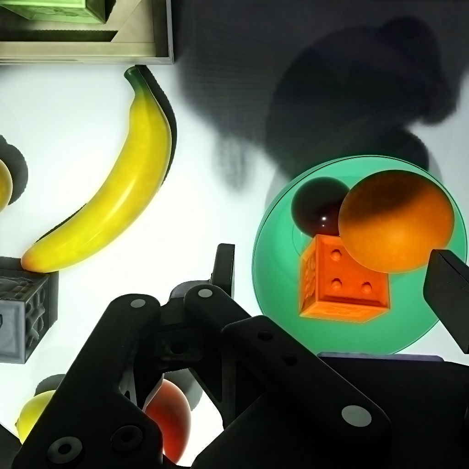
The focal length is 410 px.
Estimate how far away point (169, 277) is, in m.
0.367
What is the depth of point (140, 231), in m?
0.353
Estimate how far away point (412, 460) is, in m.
0.071
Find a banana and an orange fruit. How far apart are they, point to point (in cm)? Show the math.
Banana: pixel (99, 226), depth ≈ 31.3 cm
Orange fruit: pixel (403, 234), depth ≈ 24.4 cm
Difference across the image ≈ 20.2 cm
Depth difference = 31.3 - 24.4 = 6.9 cm
Straight-line distance = √(difference across the image² + depth difference²) = √(20.2² + 6.9²) = 21.3 cm
